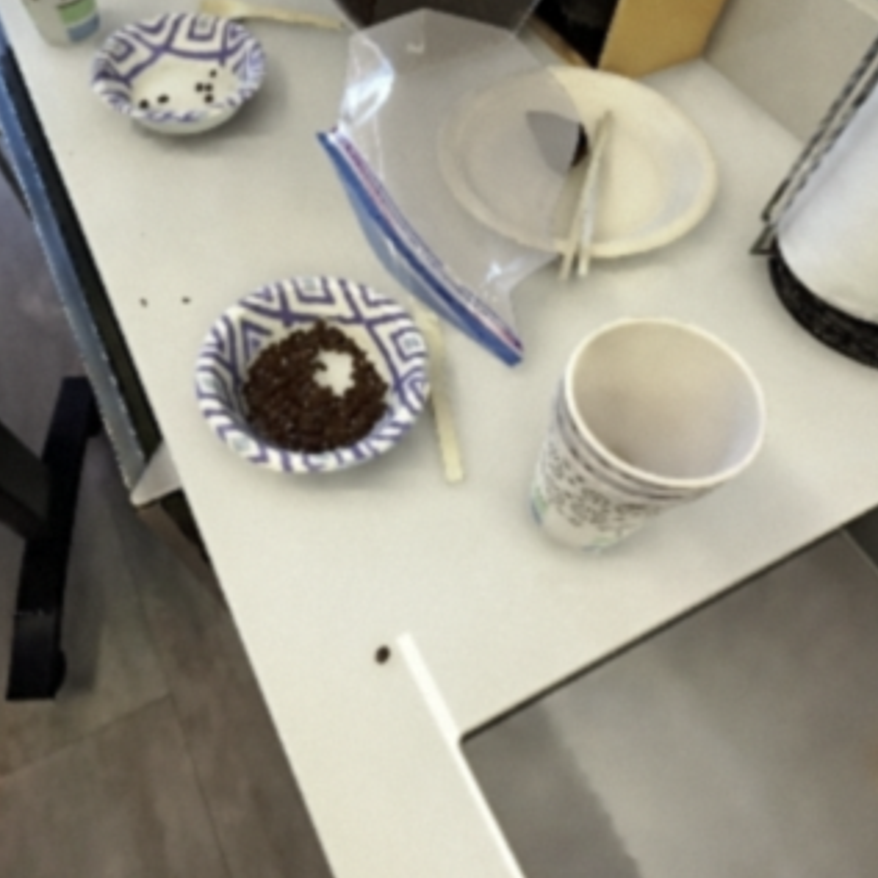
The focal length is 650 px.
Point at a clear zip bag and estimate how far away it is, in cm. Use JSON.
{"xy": [427, 203], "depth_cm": 46.9}
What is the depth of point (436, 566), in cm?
39.8
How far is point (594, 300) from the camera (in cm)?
49.2
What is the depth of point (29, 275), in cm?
162.0
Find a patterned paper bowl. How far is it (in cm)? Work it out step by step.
Location: (217, 369)
Endpoints: (196, 373), (428, 373)
Size in pixels = 428 - 196 = 232 px
True size ~ 14.9 cm
Distance from the camera = focal length * true size / size in pixels = 650 * 14.9 / 232 = 41.7 cm
